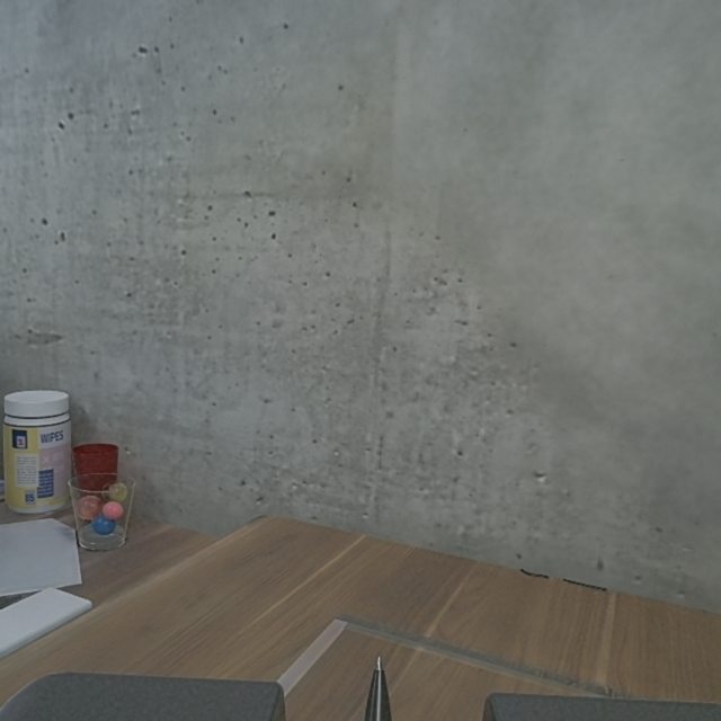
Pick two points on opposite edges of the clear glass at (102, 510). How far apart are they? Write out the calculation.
True size ≈ 12.8 cm
Endpoints: (102, 473), (102, 549)
Size in pixels = 549 − 473 = 76 px
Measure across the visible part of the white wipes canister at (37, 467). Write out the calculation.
True size ≈ 22.1 cm
Endpoints: (37, 391), (37, 513)
Size in pixels = 513 − 391 = 122 px
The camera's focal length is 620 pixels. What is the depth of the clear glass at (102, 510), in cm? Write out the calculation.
Depth = focal length × true size / size in pixels = 620 × 12.8 / 76 = 104.4 cm
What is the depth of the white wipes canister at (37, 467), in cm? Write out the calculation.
Depth = focal length × true size / size in pixels = 620 × 22.1 / 122 = 112.3 cm
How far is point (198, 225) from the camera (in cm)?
101.8
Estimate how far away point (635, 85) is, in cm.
73.0
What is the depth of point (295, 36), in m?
0.915
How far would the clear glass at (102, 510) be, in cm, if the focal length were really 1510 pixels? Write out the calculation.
Depth = focal length × true size / size in pixels = 1510 × 12.8 / 76 = 254.3 cm
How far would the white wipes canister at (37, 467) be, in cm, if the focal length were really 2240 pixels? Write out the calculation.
Depth = focal length × true size / size in pixels = 2240 × 22.1 / 122 = 405.8 cm
